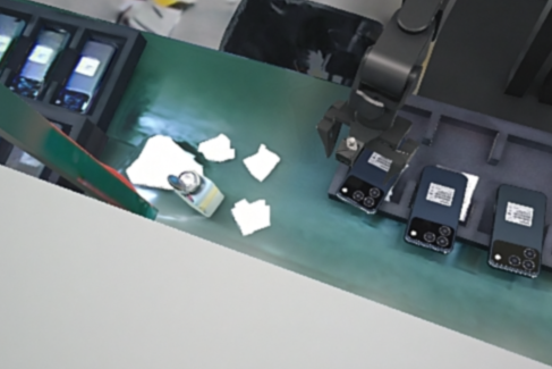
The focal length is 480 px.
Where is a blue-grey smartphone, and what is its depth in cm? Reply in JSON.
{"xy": [429, 201], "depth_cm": 80.4}
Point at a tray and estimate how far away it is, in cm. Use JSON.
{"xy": [57, 19], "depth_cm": 101.3}
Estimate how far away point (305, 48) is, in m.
1.311
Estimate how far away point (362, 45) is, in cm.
125.9
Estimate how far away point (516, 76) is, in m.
1.298
